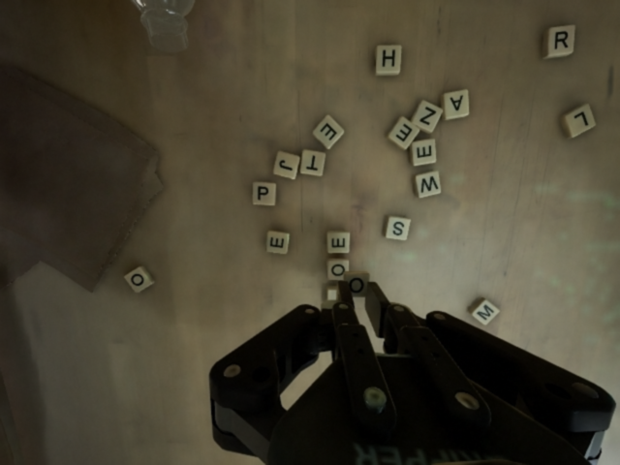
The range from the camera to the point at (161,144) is 18.6 cm.
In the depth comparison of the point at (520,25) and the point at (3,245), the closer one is the point at (520,25).
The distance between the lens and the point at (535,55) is 16.9 cm.
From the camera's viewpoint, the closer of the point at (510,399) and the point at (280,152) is the point at (510,399).
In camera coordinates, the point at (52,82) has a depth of 17.9 cm.
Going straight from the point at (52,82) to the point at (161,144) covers 9.7 cm.
